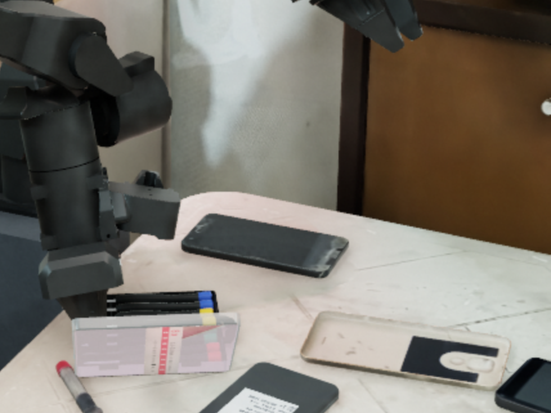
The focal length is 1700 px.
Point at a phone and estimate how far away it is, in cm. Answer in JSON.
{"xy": [310, 260], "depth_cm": 150.4}
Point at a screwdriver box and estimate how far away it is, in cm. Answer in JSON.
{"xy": [112, 358], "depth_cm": 129.9}
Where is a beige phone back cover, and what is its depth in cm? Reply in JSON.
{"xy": [438, 348], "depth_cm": 138.1}
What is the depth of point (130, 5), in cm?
207.2
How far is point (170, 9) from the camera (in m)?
2.175
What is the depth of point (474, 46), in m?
1.573
